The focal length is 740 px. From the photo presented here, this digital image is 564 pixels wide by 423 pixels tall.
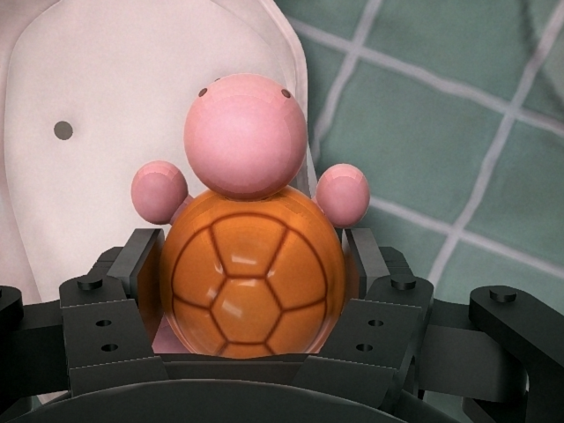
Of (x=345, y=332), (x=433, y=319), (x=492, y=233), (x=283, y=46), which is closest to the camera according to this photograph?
(x=345, y=332)

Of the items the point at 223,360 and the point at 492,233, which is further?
the point at 492,233

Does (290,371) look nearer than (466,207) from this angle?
Yes

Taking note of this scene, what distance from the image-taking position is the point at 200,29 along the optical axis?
0.677 feet

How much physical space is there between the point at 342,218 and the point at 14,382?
8.2 centimetres

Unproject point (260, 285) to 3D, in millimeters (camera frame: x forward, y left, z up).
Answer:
(164, 5, -16)

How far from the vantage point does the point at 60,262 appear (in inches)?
8.97

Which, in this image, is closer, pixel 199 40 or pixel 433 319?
pixel 433 319

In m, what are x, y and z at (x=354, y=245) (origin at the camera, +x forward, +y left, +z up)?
(0.173, -0.017, -0.008)

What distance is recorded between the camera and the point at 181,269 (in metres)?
0.171

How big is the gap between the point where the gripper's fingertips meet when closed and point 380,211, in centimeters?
5.0

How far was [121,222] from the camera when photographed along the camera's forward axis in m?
0.223

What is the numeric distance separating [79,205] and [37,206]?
13 mm

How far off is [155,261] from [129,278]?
2.3cm

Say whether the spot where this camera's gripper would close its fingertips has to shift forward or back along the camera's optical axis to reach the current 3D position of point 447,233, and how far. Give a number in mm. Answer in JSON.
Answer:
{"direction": "forward", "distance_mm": 32}

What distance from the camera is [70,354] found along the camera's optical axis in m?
0.107

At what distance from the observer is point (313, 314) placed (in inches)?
6.72

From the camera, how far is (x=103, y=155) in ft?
0.715

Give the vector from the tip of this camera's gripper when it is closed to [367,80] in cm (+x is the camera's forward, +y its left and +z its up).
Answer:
(2.2, -3.2, 5.2)

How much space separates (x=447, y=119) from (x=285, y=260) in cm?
7.4

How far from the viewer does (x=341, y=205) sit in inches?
6.99

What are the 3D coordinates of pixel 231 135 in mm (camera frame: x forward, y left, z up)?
(158, 11, 16)

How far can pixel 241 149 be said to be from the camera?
0.159 metres

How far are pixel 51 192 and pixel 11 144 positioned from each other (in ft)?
0.060

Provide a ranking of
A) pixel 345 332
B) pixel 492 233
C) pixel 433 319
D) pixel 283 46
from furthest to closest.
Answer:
pixel 492 233
pixel 283 46
pixel 433 319
pixel 345 332

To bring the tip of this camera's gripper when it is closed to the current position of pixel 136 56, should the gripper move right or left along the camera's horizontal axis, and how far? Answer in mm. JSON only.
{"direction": "left", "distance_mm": 34}

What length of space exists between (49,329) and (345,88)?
0.364 ft
